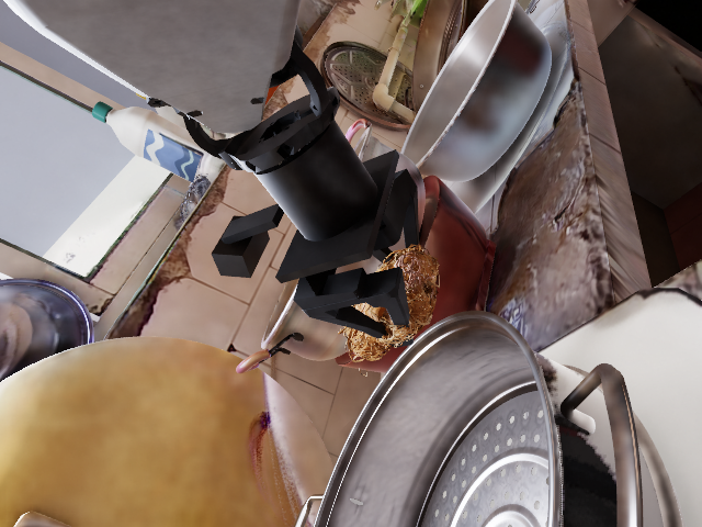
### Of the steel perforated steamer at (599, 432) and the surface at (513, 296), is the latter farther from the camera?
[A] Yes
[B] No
A

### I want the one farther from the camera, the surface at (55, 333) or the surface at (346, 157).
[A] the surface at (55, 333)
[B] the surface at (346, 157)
A

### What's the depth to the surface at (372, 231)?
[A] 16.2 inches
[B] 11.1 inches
B

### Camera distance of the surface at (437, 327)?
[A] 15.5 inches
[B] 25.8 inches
A

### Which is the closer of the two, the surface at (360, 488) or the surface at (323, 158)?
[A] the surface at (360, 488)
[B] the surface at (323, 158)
B

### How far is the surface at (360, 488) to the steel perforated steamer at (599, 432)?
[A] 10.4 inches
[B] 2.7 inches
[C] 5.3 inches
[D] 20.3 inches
A

